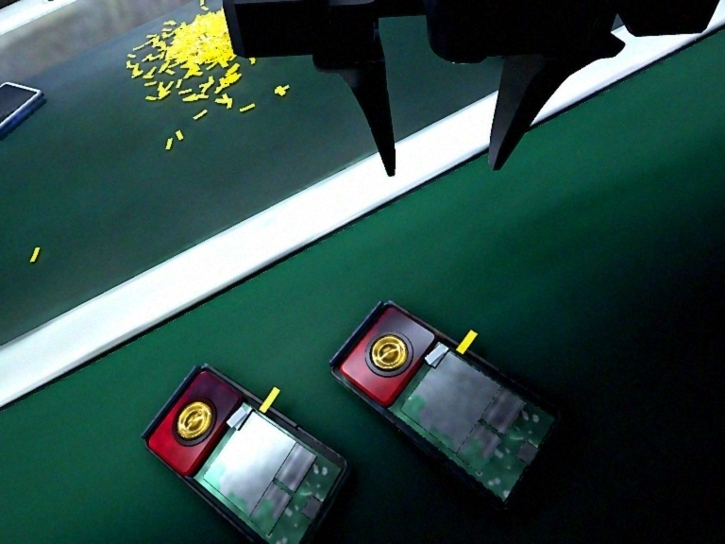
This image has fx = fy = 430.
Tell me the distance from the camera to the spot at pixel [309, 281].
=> Approximately 29.0 cm.
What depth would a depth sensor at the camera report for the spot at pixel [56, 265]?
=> Approximately 34.6 cm.
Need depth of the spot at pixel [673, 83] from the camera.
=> Approximately 31.3 cm.
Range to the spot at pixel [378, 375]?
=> Approximately 22.7 cm.
